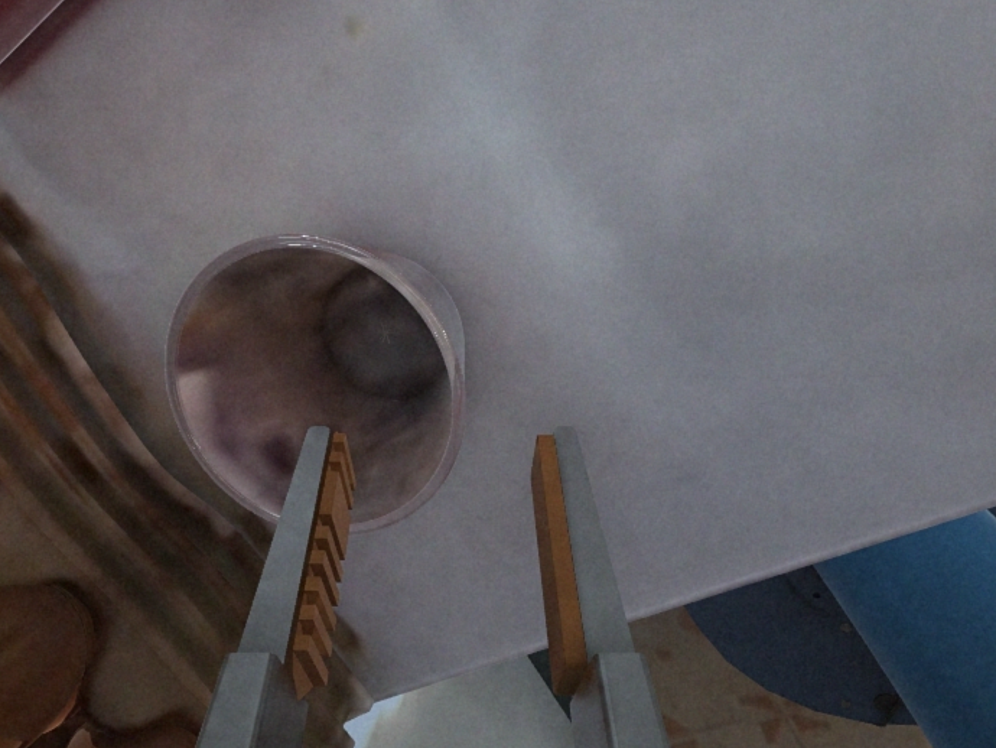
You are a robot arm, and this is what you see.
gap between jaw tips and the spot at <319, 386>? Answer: Around 79mm
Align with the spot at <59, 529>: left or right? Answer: Left
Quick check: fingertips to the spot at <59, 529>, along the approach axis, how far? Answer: Around 15mm
